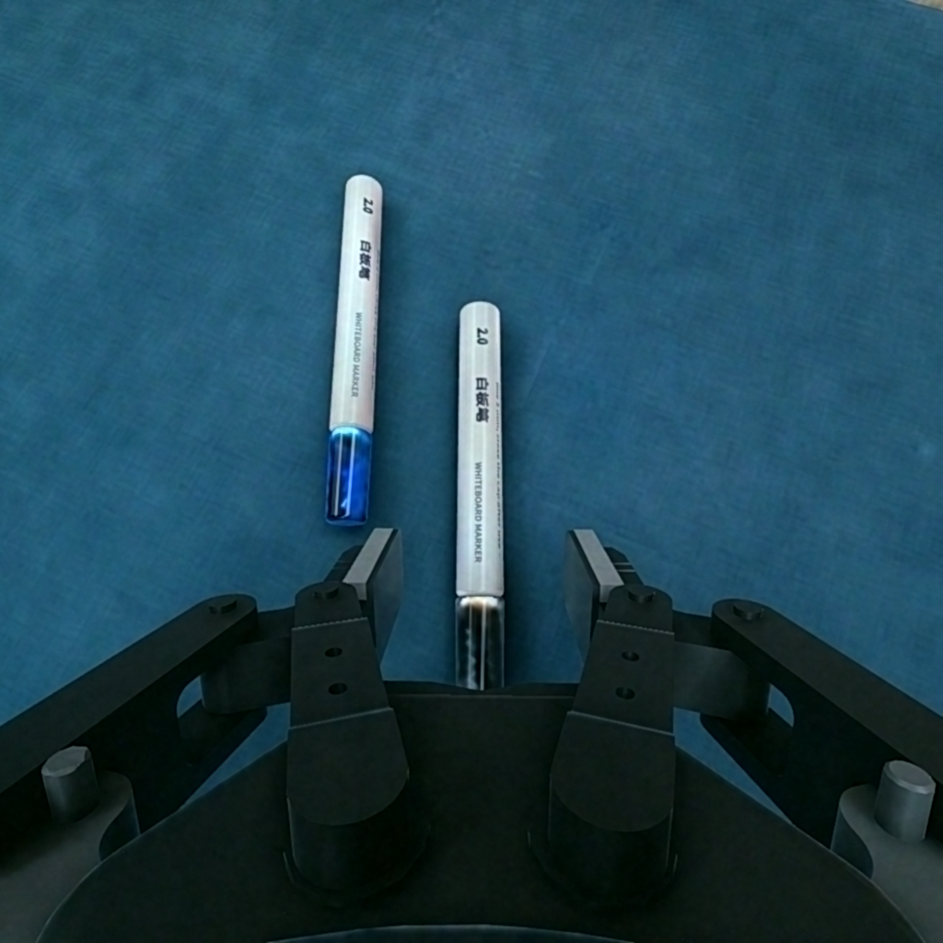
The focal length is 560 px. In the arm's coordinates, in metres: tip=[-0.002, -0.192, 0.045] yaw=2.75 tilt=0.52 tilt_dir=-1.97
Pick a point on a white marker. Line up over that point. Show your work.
White marker: at (475, 416)
Where the gripper would land: (482, 576)
Gap right in the picture ~ -0.003 m
Gap up in the picture ~ 0.055 m
Picture right, in the arm's axes = (cos(yaw), sin(yaw)) = (cos(2.75), sin(2.75)) = (-0.924, 0.382)
Picture up, in the arm's axes = (-sin(yaw), cos(yaw)) = (-0.382, -0.924)
Move = gap right * picture right + gap up * picture up = -0.003 * (-0.924, 0.382) + 0.055 * (-0.382, -0.924) = (-0.018, -0.052) m
Goal = tip + move = (-0.002, -0.192) + (-0.018, -0.052) = (-0.020, -0.244) m
Distance to move = sqrt((-0.018)**2 + (-0.052)**2) = 0.055 m
Lined up before the move (within 0.02 m)? 0.055 >= 0.02, so no
